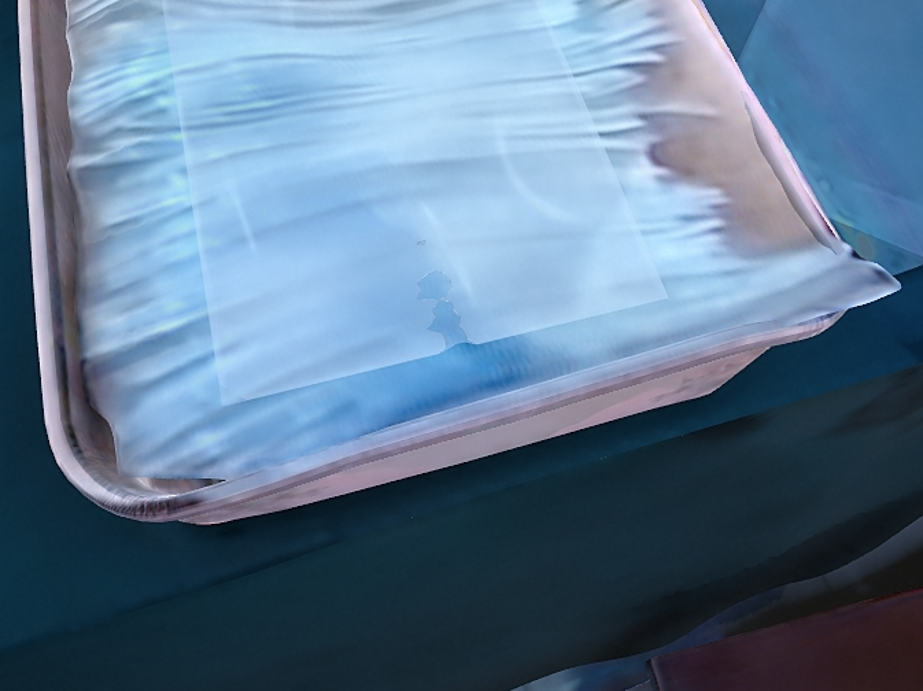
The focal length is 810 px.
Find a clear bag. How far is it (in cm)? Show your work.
Position in the image: (436, 150)
Opposite edges: (185, 163), (570, 69)
Span in the image = sqrt((570 - 185)^2 + (163 - 69)^2) = 396 px
True span: about 11.8 cm
Distance = focal length * true span / span in the image = 810 * 11.8 / 396 = 24.1 cm
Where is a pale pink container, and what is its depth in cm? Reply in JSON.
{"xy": [173, 499], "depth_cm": 18.9}
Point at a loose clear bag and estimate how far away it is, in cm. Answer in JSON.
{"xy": [845, 40], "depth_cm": 39.0}
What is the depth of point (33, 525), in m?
0.253
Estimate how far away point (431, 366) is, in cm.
20.6
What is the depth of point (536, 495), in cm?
29.4
